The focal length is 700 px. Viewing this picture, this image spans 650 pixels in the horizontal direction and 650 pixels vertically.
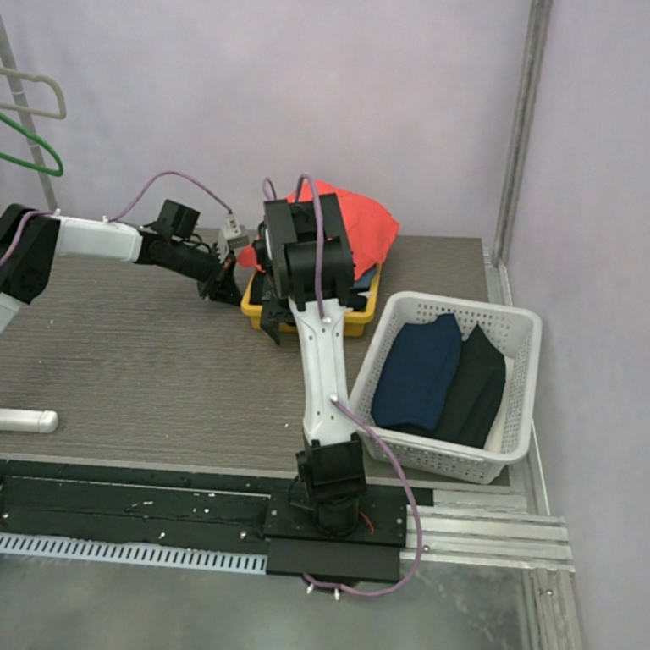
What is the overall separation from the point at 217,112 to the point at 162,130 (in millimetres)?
133

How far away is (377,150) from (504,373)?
58.8 cm

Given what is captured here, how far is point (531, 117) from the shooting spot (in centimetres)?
139.7

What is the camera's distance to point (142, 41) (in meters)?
1.394

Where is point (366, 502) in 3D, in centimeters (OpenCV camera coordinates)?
(5.9, 25.5, 101.1)

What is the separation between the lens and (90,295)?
4.762 feet

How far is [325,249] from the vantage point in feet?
2.737

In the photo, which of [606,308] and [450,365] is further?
[450,365]

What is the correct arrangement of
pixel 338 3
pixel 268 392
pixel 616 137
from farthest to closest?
1. pixel 338 3
2. pixel 268 392
3. pixel 616 137

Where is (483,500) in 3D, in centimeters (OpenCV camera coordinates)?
(23.6, 26.2, 104.6)

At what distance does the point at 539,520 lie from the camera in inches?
39.53

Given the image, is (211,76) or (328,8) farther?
(211,76)

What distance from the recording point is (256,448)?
1.118 meters

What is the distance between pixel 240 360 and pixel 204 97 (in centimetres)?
57.2

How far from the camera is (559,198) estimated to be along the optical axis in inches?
44.49

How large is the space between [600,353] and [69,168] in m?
1.232

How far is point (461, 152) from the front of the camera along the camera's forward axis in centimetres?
147.3
